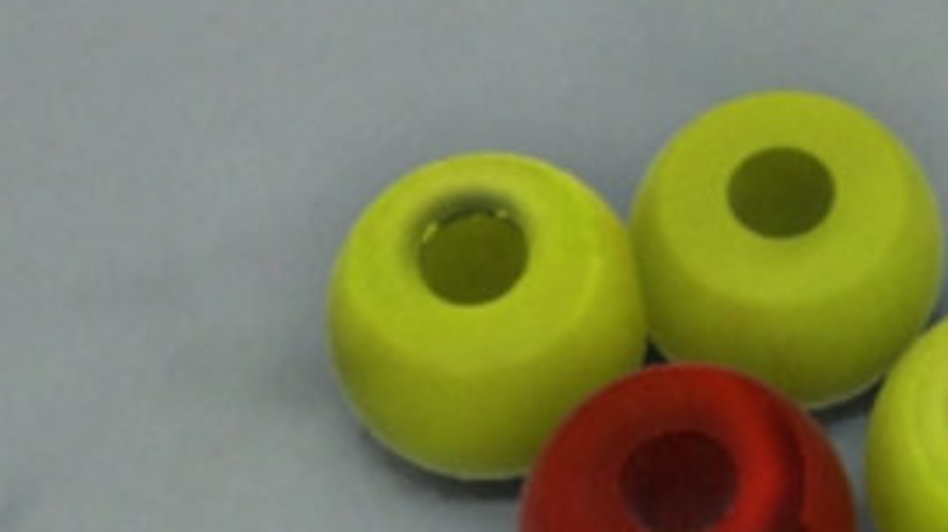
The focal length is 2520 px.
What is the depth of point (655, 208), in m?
0.219
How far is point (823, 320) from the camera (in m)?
0.213
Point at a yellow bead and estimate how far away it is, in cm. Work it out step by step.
Position in the image: (753, 201)
Edges: (636, 189), (937, 295)
Span in pixels = √((937 - 636)² + (295 - 189)²) = 319 px
Physical span ≈ 2.8 cm
Depth = focal length × physical span / span in pixels = 2520 × 2.8 / 319 = 22.1 cm
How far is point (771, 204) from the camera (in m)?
0.229
